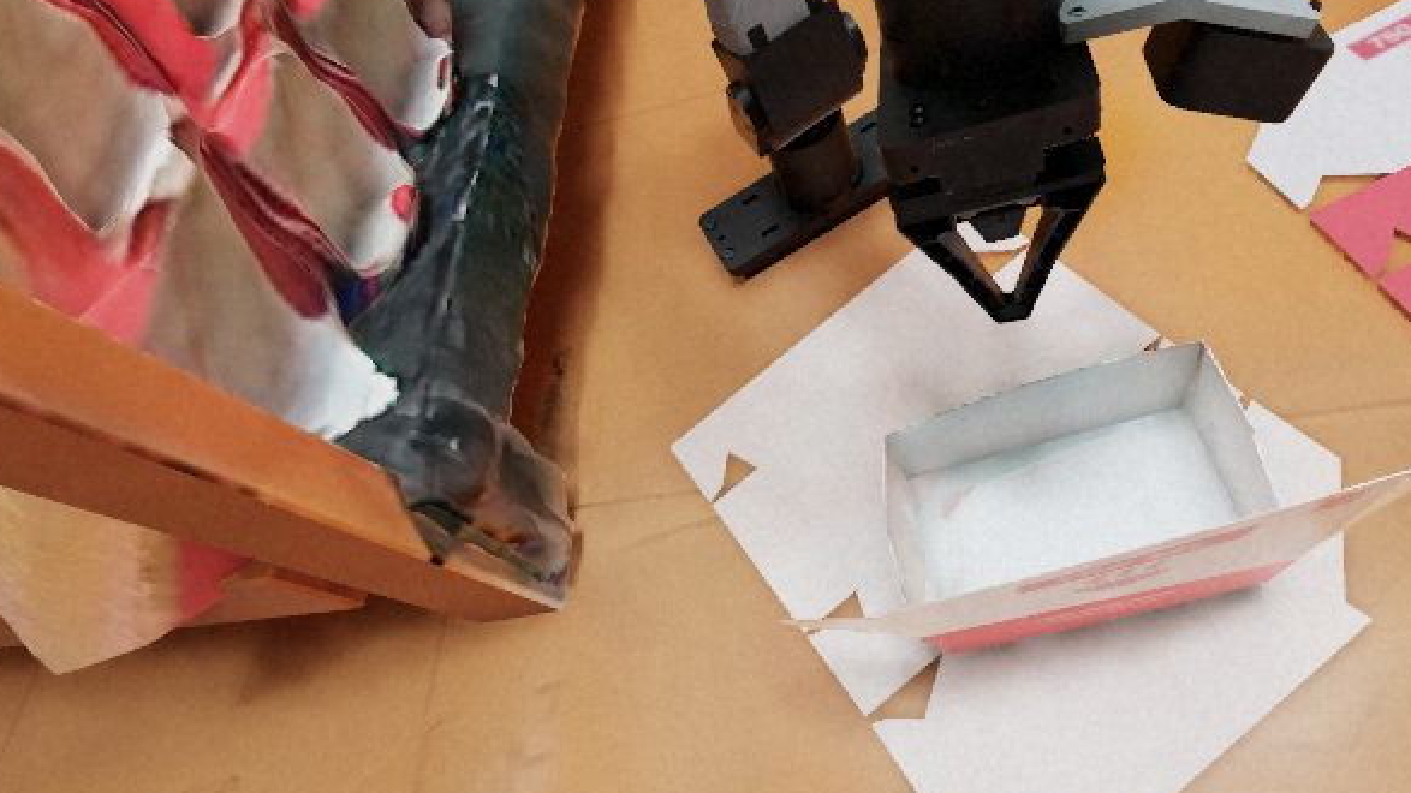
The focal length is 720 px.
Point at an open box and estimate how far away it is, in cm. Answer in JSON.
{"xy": [1082, 489], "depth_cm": 42.1}
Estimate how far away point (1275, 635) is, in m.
0.367
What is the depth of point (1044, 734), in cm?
37.7
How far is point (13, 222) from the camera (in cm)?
26.7
